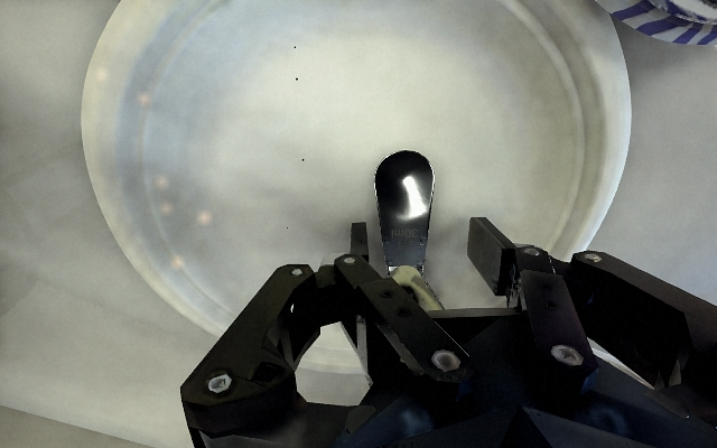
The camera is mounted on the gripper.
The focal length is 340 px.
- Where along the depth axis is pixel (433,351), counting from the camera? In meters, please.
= 0.073
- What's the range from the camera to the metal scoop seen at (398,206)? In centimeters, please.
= 16.3
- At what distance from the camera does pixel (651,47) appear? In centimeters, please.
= 13.9
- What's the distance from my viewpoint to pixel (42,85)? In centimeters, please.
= 13.6
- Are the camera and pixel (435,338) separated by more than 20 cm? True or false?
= False.
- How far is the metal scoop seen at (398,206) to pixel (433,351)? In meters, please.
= 0.097
